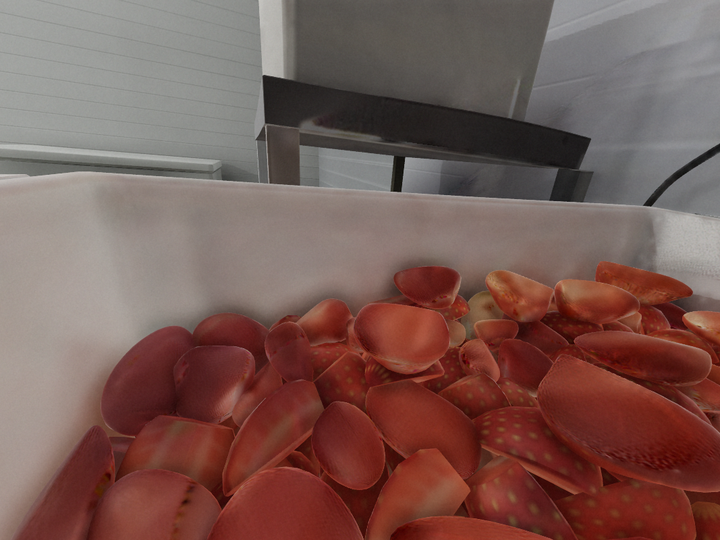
The surface at column 496, row 399 lies at roughly 8.3 centimeters from the camera.
By my estimate, the surface at column 455, row 462 is 6.6 centimeters from the camera.
From where the picture was taken, the surface at column 496, row 470 is about 6.5 centimeters away.
From the lens, the surface at column 402, row 437 is about 7.2 centimeters away.
The straight-line distance between the surface at column 455, row 462 and the surface at column 496, row 399 is 2.6 centimeters.
